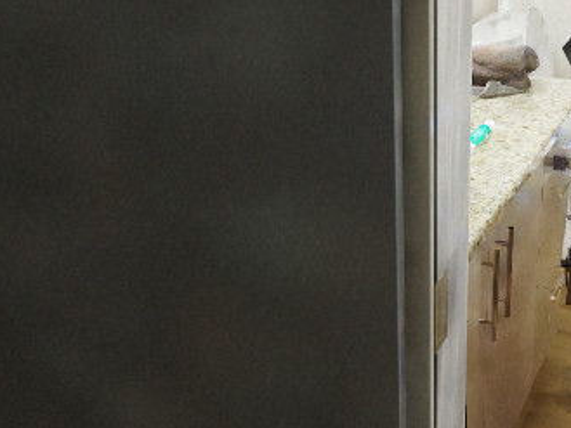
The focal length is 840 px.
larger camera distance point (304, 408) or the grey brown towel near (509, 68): the grey brown towel near (509, 68)
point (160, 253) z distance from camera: 1112 millimeters
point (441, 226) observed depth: 1003 millimeters
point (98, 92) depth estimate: 1039 millimeters
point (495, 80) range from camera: 2070 millimeters
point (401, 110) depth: 932 millimeters
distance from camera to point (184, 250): 1094 millimeters
